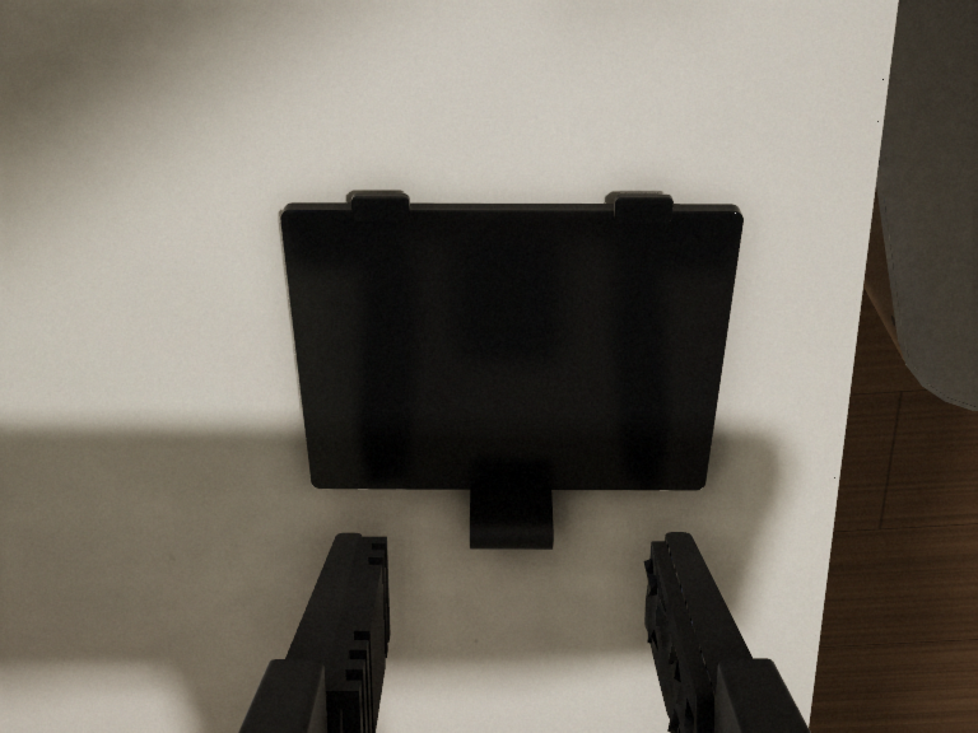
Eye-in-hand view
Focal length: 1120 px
> How wide is the black battery cover at pixel (x=610, y=372), so I know how far to open the claw?
a) 1.2 inches
b) 4.5 inches
c) 2.4 inches
c
> What is the distance between the camera and the black battery cover at pixel (x=610, y=372)?
a) 11.5 inches
b) 6.2 inches
b
